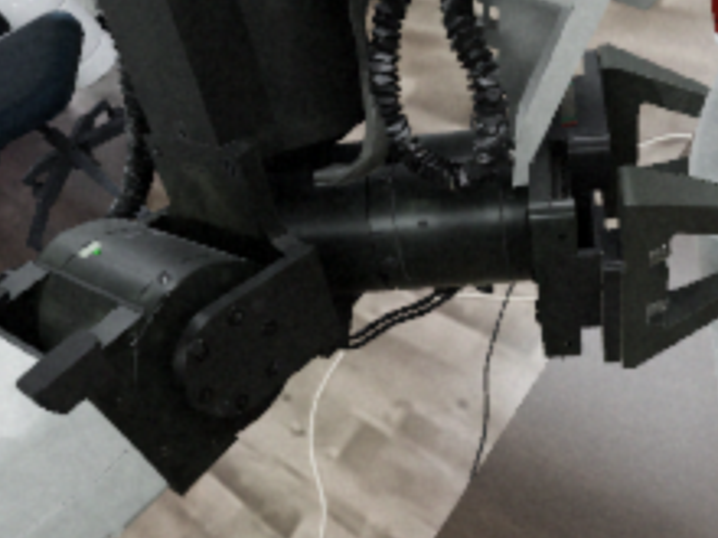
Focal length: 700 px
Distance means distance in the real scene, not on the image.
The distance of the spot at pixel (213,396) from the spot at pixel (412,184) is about 9.4 cm.
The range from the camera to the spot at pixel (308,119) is 23.1 cm.
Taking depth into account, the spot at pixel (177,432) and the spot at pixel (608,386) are 40.3 cm apart.
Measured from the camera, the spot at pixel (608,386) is 52.4 cm away.
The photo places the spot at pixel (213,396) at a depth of 20.8 cm.
